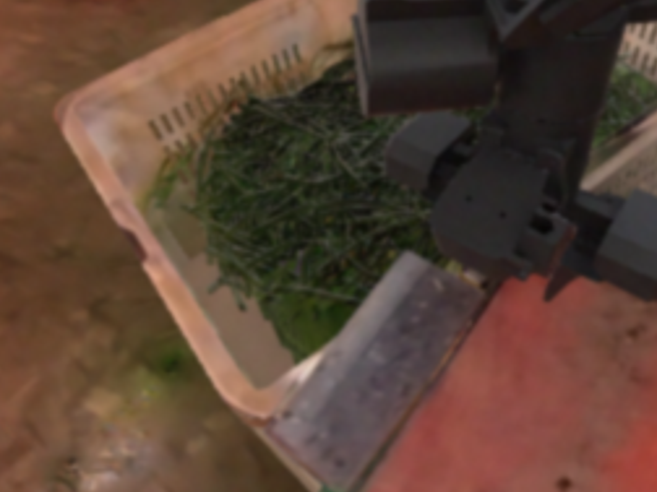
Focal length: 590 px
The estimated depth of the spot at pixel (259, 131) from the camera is 783 millimeters.
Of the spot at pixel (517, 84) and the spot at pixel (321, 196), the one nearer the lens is the spot at pixel (517, 84).
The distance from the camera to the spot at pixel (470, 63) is 252 millimeters.
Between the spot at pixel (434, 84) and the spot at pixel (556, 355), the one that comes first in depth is the spot at pixel (434, 84).
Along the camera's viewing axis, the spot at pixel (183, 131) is 802 millimeters out.
